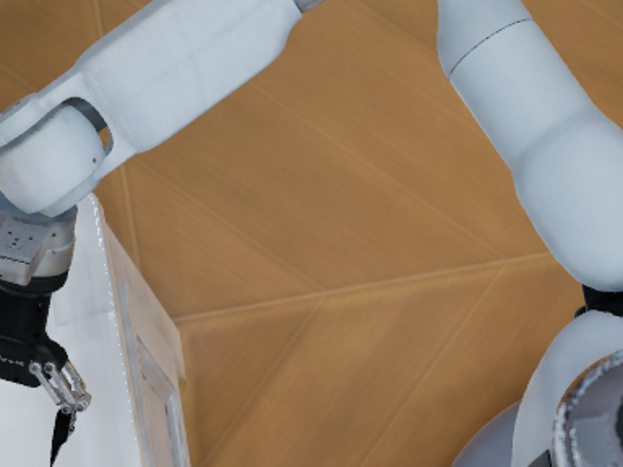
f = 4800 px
what is distance of the spot at (596, 75) to the camera
Approximately 17.3 feet
How far from the spot at (190, 10) is the spot at (596, 75)?
Approximately 4.3 feet
The spot at (90, 73) and the spot at (580, 407): distance?
Approximately 2.0 feet
Report the depth value at the spot at (90, 73).
Approximately 13.3 feet
Of the spot at (190, 10) and the spot at (312, 167), which one is farther from the camera?
The spot at (312, 167)
i need the depth for the spot at (125, 49)
Approximately 13.2 feet
If I'm looking through this camera, how far away is the spot at (580, 407)?
Approximately 12.1 feet
